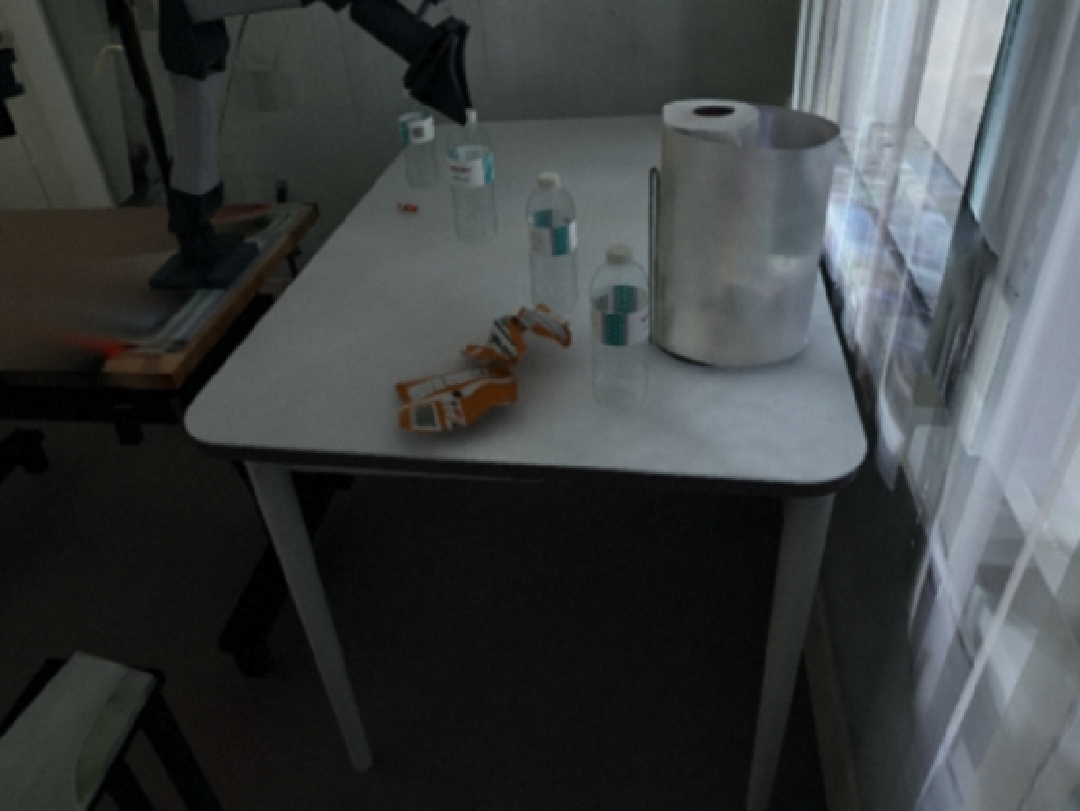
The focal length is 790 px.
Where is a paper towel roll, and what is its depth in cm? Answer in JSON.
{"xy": [734, 287], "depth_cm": 89.5}
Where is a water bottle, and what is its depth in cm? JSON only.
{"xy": [608, 289], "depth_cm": 82.3}
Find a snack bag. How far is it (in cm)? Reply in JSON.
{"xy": [480, 390], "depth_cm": 91.0}
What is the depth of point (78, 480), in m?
2.144
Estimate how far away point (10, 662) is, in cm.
166.2
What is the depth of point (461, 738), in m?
1.431
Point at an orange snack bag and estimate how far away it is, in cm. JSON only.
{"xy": [504, 328], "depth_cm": 96.6}
